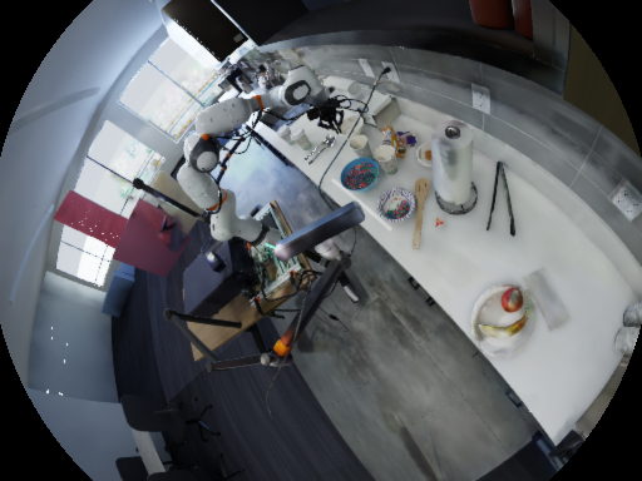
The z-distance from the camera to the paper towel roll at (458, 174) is 56 centimeters.
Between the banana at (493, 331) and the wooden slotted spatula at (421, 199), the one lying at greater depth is the wooden slotted spatula.
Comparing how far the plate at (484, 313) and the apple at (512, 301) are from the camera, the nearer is the apple.
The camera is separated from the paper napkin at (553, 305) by 43 centimeters.
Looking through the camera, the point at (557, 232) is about 49 centimeters away.
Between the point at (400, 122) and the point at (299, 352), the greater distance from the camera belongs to the point at (299, 352).
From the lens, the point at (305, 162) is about 123 centimeters away.
